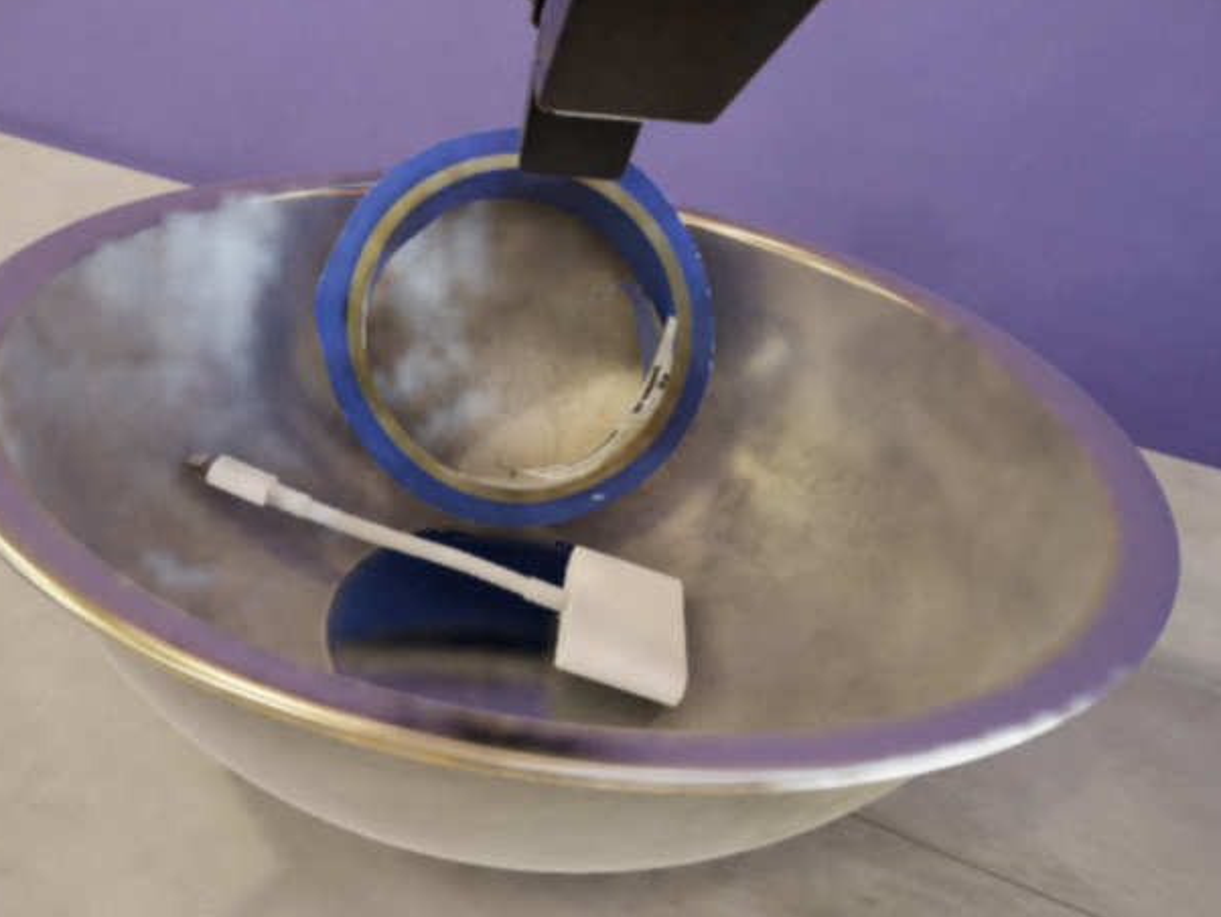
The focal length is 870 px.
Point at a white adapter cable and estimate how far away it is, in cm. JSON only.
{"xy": [627, 646], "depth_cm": 18.1}
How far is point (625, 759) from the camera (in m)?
0.08
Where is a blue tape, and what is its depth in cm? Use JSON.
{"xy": [473, 177], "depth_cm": 20.8}
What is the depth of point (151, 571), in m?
0.17
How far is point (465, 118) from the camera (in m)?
0.38
